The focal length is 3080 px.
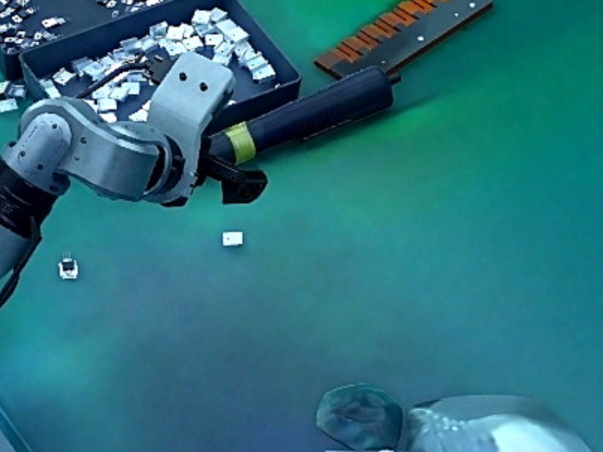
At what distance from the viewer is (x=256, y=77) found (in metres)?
2.88

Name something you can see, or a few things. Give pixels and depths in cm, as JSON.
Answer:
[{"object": "small translucent bag", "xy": [347, 424], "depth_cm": 256.1}, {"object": "black electric screwdriver", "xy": [244, 142], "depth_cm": 278.5}, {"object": "slotted jig", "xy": [421, 35], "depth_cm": 292.6}]

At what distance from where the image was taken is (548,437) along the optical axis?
2.55m

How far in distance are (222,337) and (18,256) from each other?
0.31 meters

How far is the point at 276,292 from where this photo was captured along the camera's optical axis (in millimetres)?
2688

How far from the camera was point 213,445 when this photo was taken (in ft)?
8.39

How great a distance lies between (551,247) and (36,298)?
0.46 meters

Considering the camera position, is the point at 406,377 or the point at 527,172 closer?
the point at 406,377

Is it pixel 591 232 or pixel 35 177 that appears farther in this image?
pixel 591 232

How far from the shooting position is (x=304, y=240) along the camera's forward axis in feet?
8.97

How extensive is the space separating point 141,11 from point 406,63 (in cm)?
25.5

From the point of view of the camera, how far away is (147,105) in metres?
2.85

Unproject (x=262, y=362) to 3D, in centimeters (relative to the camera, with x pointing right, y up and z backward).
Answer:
(-3.3, -11.7, -262.7)

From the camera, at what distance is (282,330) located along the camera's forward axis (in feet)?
8.71

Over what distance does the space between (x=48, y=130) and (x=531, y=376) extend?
0.51m

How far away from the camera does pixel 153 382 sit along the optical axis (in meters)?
2.61

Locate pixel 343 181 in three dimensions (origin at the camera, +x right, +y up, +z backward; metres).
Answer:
(0.038, 0.040, -2.791)
